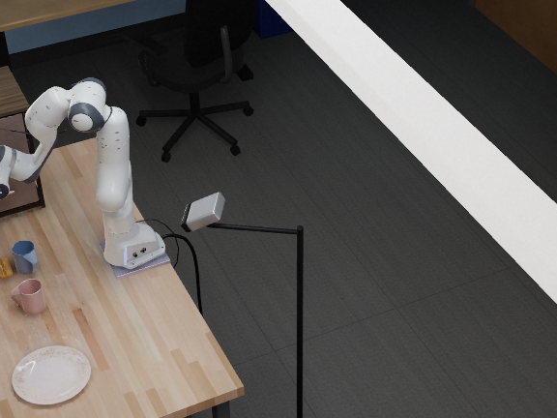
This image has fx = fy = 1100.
Less than 2 m from the camera: is that where point (299, 357) is? Reply YES or NO. NO
How far is point (215, 280) to the white plate seen at (38, 378)? Reply in plain English. In the real scene, point (215, 280) and the white plate seen at (38, 378) are separated by 1.58 m, point to point.
Kindly provide the distance between the pink cup seen at (37, 302) and point (348, 264). Reply in plain English. The Euclidean distance from the pink cup seen at (37, 302) to point (348, 264) measures 1.79 m.
